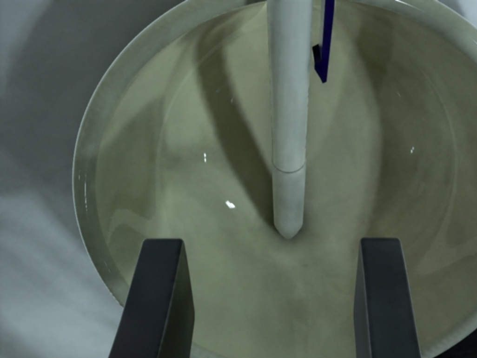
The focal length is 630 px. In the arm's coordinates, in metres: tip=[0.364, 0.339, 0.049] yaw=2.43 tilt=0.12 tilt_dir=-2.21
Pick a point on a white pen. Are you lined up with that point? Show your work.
White pen: pixel (288, 46)
Going straight down, the gripper lands at: (283, 138)
Offset right in the picture ≈ 0.002 m
Offset up in the picture ≈ 0.030 m
Picture right, in the arm's axes = (cos(yaw), sin(yaw)) = (cos(2.43), sin(2.43)) = (-0.757, 0.653)
Picture up, in the arm's axes = (-sin(yaw), cos(yaw)) = (-0.653, -0.757)
Move = offset right · picture right + offset up · picture up = 0.002 · (-0.757, 0.653) + 0.030 · (-0.653, -0.757) = (-0.021, -0.021) m
Target = tip + move = (0.364, 0.339) + (-0.021, -0.021) = (0.343, 0.318) m
Length of the move = √((-0.021)² + (-0.021)²) = 0.030 m
Lined up (within 0.02 m)? 0.030 ≥ 0.02, so no
